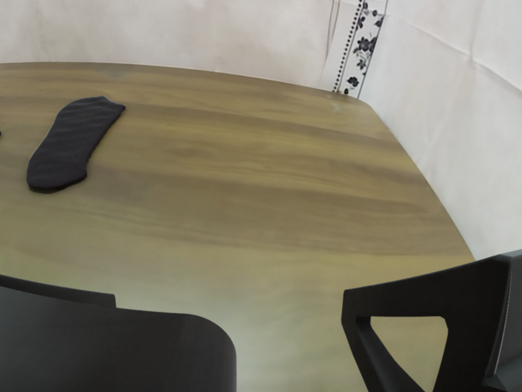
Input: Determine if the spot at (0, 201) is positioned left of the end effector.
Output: Yes
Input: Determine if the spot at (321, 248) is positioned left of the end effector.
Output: No
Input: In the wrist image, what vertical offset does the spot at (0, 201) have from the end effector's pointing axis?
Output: Up: 3.4 cm
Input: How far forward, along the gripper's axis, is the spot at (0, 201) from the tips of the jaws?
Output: 9.9 cm
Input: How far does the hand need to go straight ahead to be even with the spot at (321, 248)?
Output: 12.4 cm
